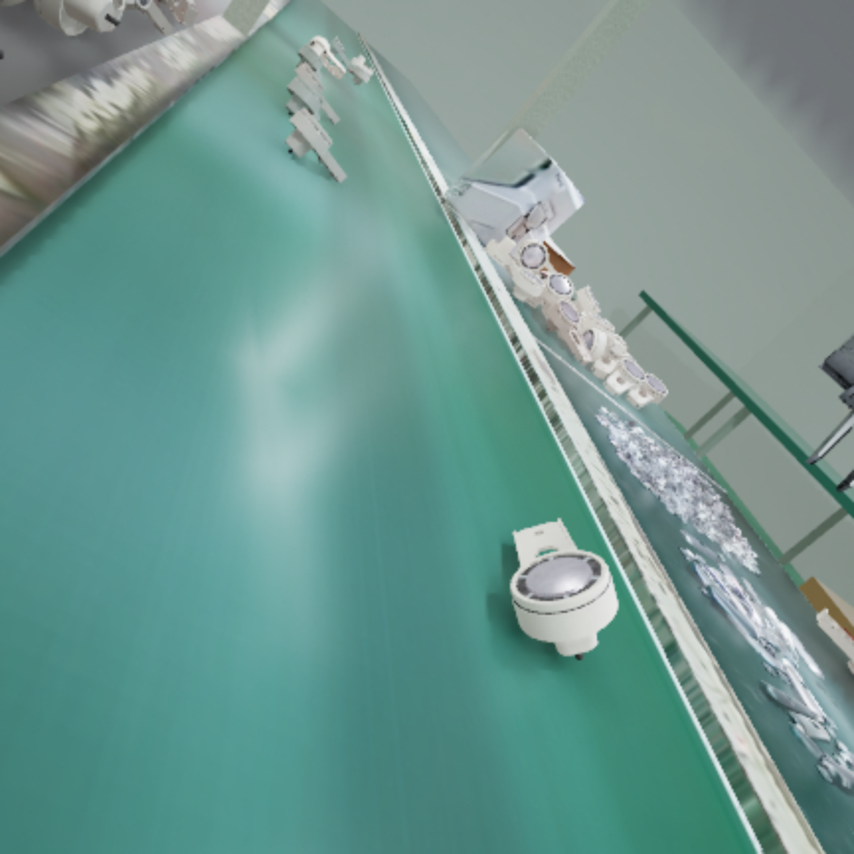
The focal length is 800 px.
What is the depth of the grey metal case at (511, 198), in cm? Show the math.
Real size ≈ 15.7 cm
Opposite edges: (475, 233), (553, 160)
Apparent size = sqrt((553 - 475)^2 + (233 - 160)^2) = 107 px
Distance from the camera = focal length * real size / apparent size = 800 * 15.7 / 107 = 117.4 cm
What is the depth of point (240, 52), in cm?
105.4
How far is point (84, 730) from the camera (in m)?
0.17
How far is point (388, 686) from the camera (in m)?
0.26
